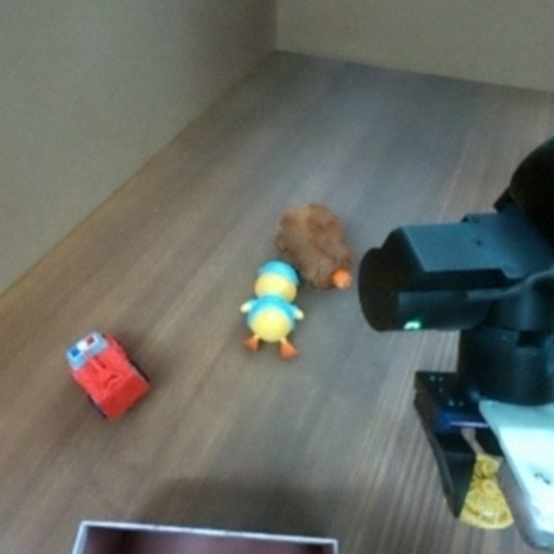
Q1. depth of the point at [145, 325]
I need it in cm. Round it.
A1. 47 cm

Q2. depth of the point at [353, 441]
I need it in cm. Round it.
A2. 39 cm

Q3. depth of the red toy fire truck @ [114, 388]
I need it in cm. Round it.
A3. 35 cm

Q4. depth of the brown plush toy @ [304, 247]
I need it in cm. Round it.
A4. 46 cm

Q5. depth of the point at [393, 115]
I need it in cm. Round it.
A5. 74 cm

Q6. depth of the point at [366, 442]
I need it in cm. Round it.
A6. 39 cm

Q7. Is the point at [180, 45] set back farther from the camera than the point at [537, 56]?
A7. no

